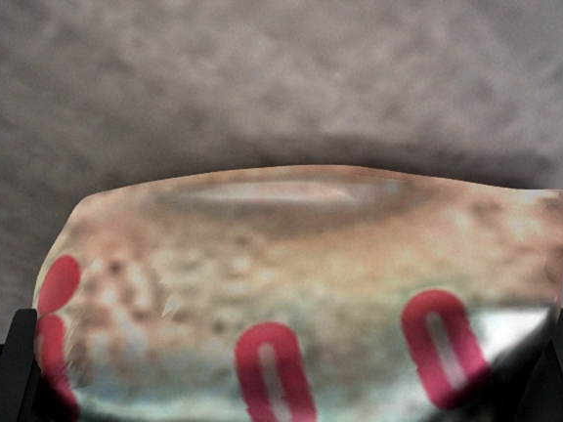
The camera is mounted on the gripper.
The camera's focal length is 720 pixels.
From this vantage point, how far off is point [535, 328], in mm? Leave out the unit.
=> 101
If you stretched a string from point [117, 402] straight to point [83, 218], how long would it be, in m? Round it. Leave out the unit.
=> 0.03
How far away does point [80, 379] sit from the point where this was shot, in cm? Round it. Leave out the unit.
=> 10
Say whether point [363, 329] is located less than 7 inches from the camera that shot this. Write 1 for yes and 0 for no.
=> 1
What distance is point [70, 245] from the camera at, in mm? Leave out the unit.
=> 118
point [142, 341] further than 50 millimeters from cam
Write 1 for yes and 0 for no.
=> 1
